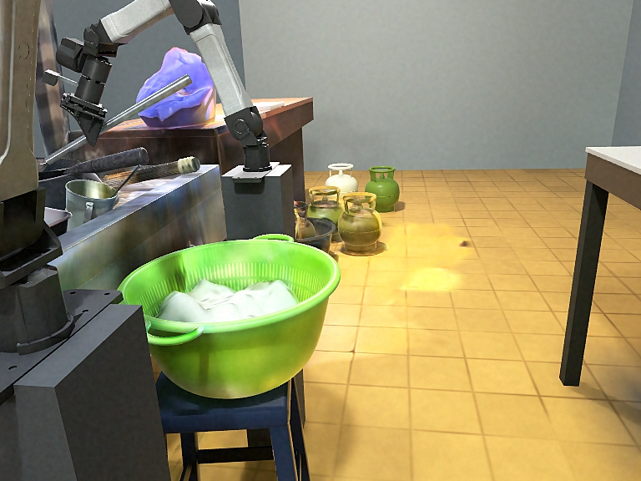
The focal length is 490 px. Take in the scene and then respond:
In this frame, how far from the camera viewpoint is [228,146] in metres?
1.83

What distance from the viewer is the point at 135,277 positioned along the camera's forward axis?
0.85 meters

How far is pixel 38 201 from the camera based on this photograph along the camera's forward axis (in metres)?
0.43

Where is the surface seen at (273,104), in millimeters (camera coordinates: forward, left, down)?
(2493, 238, -684)

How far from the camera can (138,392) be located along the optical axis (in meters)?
0.50

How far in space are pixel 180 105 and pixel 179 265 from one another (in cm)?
89.7

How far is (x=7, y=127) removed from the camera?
1.226 feet

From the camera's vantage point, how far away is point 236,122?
1.13 meters

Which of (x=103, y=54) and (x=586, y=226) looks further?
(x=586, y=226)

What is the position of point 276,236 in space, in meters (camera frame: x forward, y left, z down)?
(1.031, 0.091, -0.008)

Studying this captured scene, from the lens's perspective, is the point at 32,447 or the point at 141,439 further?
the point at 141,439

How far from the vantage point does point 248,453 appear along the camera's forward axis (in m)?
1.10

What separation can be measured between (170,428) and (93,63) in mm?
871

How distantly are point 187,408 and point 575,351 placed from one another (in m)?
1.29

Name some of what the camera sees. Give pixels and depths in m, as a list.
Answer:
- black wok [126,159]: 1.123 m
- gas cylinder [356,229]: 2.798 m
- green plastic colander basket [270,348]: 0.723 m
- bamboo wok brush [148,174]: 1.373 m
- long silver metal ladle [179,83]: 1.274 m

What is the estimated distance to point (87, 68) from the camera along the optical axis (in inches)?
46.39

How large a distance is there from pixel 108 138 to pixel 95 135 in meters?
0.56

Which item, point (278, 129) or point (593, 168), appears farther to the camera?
point (278, 129)
